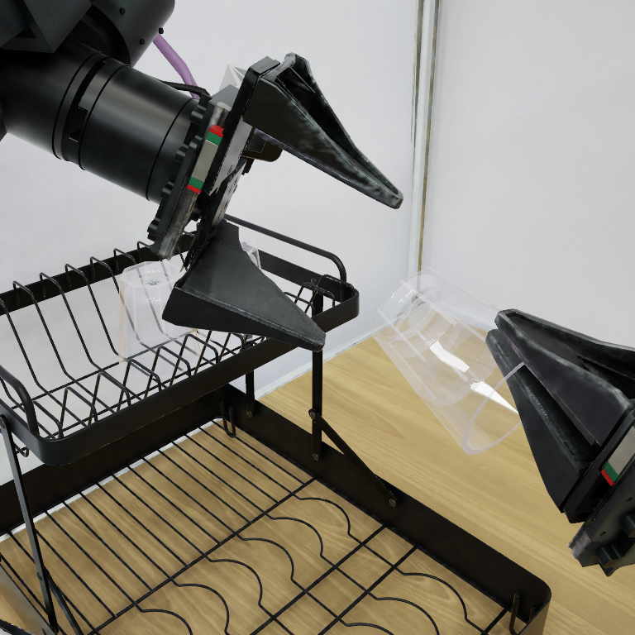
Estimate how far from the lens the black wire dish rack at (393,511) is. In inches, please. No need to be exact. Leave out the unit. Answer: 25
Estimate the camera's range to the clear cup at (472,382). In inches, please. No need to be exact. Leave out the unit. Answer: 12
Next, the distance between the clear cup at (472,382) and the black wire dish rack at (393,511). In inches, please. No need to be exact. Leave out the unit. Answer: 15
